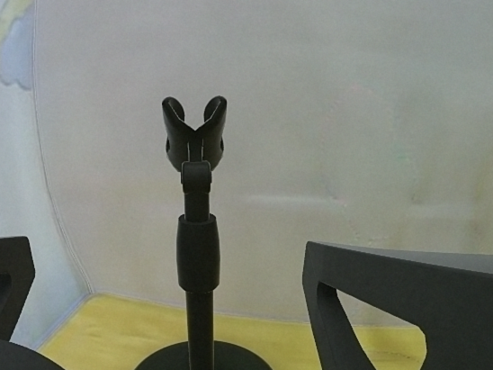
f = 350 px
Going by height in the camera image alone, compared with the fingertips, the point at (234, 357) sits lower.
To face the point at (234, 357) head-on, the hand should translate 0.03 m right and 0.14 m down.
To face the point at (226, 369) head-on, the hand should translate 0.03 m right and 0.14 m down.
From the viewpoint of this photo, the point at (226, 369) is 0.22 m away.
